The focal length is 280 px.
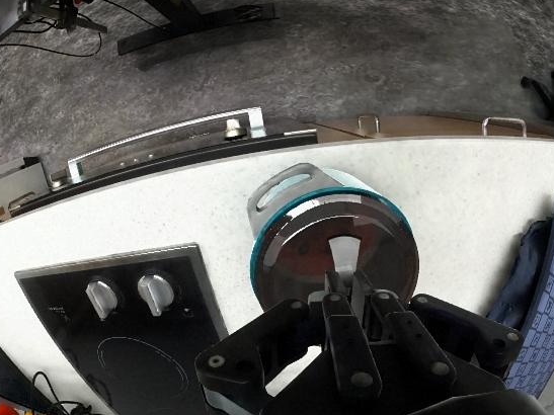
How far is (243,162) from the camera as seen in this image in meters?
0.23

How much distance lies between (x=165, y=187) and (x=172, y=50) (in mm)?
990

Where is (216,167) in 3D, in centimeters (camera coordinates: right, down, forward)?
(-5.1, -3.4, 23.1)

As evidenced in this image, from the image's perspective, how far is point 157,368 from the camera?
0.31 metres

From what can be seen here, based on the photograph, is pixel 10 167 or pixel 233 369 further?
pixel 10 167

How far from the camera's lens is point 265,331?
0.10m

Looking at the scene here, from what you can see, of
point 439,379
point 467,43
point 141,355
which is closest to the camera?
point 439,379

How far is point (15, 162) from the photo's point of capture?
85.7 cm

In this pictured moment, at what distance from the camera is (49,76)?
916mm

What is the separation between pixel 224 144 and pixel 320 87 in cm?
79.7

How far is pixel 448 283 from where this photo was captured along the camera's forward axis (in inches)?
11.05

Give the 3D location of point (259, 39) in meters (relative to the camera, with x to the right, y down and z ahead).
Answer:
(-0.069, -0.652, 0.947)

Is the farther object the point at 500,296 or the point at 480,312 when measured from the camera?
the point at 480,312

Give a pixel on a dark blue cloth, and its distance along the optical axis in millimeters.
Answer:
(522,272), 238 millimeters

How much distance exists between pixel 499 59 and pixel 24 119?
7.825 ft

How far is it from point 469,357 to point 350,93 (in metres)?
1.09

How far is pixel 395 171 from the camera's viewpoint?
0.773ft

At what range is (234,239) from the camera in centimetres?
25.4
